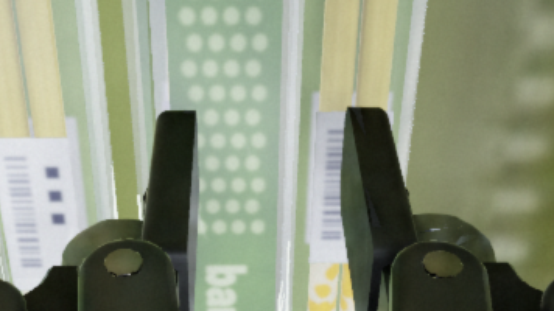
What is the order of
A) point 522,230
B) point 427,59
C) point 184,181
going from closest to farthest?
point 184,181 < point 427,59 < point 522,230

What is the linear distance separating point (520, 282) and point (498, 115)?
69mm

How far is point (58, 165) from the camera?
171 millimetres

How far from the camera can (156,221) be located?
0.136 meters

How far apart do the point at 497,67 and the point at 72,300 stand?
0.325ft

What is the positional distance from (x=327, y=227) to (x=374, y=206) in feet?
0.170

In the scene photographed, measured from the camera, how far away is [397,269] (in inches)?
4.94

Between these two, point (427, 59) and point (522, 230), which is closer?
point (427, 59)

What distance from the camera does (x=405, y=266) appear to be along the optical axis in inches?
4.93

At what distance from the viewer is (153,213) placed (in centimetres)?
13.8

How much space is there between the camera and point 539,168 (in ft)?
0.663

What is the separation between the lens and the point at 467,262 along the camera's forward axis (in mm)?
126

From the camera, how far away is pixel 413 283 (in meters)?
0.122

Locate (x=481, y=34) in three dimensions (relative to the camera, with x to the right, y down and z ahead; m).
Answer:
(0.039, -0.023, 0.184)

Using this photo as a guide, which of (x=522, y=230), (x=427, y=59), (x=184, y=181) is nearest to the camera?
(x=184, y=181)

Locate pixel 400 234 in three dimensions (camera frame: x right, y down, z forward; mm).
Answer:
(17, 11, 134)

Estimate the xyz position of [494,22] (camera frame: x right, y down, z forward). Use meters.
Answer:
(0.041, -0.025, 0.182)

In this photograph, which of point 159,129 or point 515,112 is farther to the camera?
point 515,112

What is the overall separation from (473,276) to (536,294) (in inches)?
0.44

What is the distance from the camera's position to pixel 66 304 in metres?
0.127

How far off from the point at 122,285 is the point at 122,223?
0.063 ft

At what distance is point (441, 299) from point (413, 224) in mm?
19
